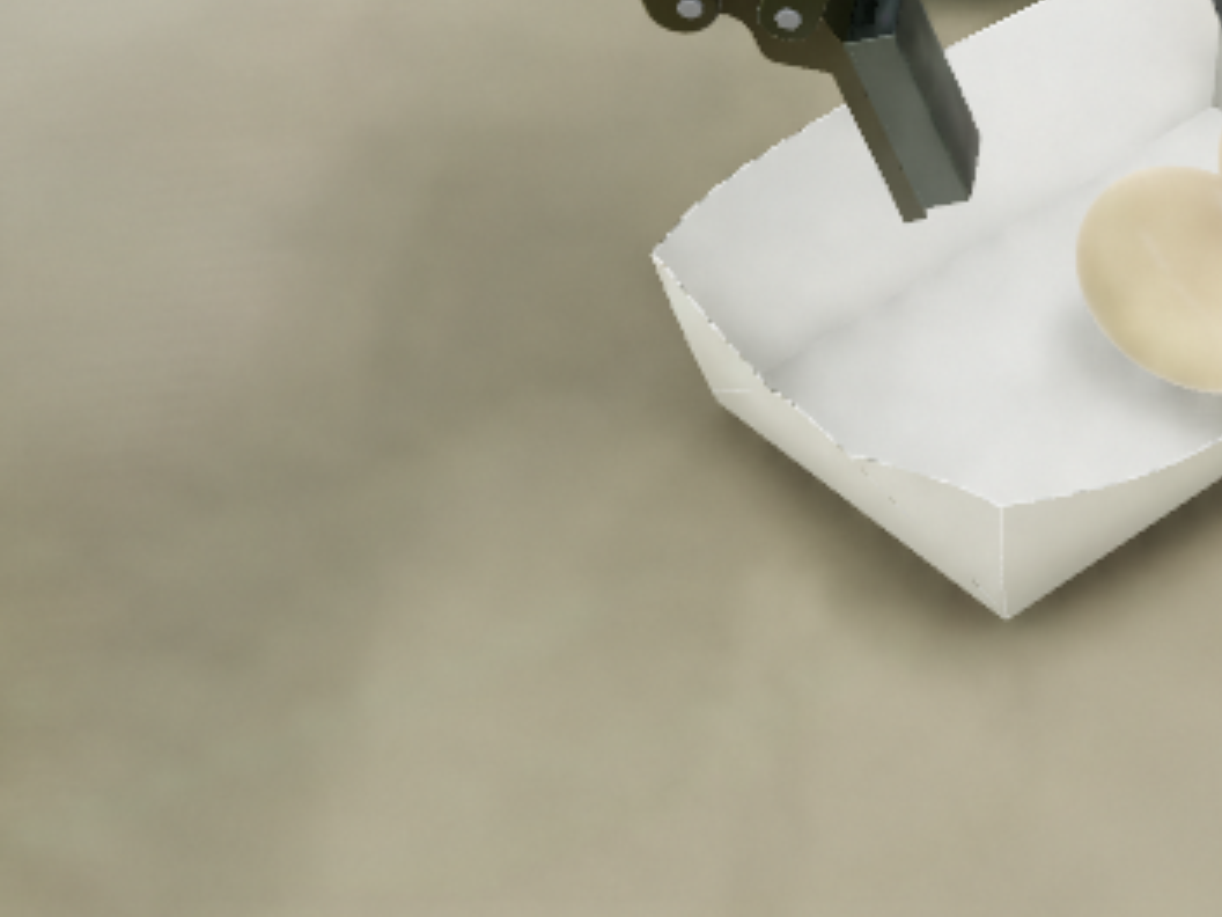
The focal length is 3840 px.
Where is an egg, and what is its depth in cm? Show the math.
Location: (1209, 307)
Edges: (1197, 166), (1197, 388)
Size in pixels = 388 - 166 = 222 px
Physical size ≈ 4.5 cm
Distance = focal length × physical size / size in pixels = 3840 × 4.5 / 222 = 77.8 cm
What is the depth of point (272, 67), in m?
0.886
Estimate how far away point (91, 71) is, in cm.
88.6
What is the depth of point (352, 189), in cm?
84.9
